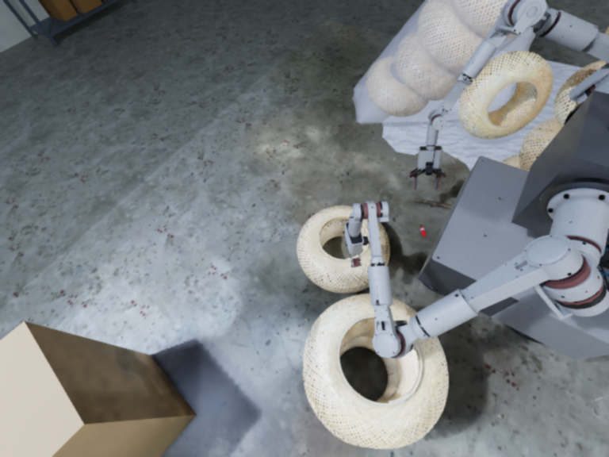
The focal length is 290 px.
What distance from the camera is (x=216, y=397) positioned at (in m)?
1.189

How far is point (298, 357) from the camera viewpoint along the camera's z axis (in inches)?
48.92

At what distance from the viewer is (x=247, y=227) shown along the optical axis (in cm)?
160.5

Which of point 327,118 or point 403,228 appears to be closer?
point 403,228

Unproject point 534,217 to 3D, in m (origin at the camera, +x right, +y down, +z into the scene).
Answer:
(0.650, -0.030, 0.821)

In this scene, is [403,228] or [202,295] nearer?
[202,295]

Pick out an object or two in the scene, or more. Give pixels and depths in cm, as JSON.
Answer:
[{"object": "natural bamboo basket", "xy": [518, 74], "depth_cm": 146.4}]

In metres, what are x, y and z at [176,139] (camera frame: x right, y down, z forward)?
(-0.894, -0.623, 2.031)

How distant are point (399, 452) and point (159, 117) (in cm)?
244.8

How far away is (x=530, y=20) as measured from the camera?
765 millimetres

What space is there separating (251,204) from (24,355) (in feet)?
3.723

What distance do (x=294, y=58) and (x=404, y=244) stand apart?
6.179 feet

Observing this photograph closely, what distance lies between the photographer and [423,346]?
839 mm

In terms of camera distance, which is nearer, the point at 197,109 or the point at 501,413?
the point at 501,413

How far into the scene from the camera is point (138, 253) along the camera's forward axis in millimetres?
1575

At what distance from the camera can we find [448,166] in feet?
5.615

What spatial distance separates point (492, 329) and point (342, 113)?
1.564m

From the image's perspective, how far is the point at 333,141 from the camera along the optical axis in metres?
1.894
